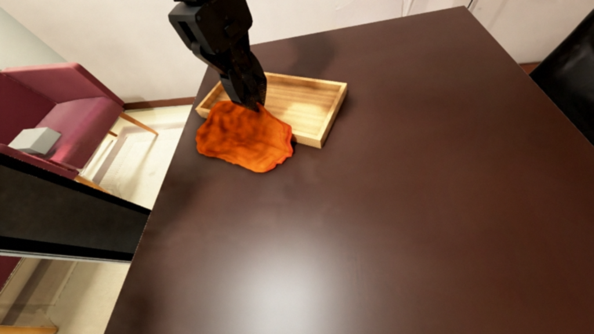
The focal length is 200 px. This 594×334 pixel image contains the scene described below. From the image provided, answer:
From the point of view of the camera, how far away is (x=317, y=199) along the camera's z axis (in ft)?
1.024

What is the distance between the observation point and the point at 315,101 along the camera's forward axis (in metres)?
0.410

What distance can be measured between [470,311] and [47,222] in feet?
2.263

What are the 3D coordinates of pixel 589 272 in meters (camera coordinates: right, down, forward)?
(0.322, 0.116, 0.216)

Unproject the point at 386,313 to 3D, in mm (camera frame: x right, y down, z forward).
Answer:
(104, 171, 228)

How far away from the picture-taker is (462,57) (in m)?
0.411

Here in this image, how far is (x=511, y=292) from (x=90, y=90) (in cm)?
191.8

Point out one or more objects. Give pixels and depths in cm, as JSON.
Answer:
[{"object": "wooden tray", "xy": [333, 111], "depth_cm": 36.5}, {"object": "pale grey box", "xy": [27, 145], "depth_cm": 100.1}, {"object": "orange cloth", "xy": [258, 140], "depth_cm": 38.1}]

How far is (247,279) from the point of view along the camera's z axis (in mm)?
272

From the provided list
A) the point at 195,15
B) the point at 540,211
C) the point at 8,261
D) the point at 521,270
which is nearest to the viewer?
the point at 195,15

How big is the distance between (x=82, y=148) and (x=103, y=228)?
1.014 meters

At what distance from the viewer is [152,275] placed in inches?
11.70

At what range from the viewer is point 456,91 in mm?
370

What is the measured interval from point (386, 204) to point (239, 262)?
0.232 m

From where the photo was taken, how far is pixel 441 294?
0.749 ft

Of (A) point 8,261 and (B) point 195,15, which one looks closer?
(B) point 195,15

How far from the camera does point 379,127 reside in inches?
14.15

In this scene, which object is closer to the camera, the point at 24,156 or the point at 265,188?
the point at 265,188
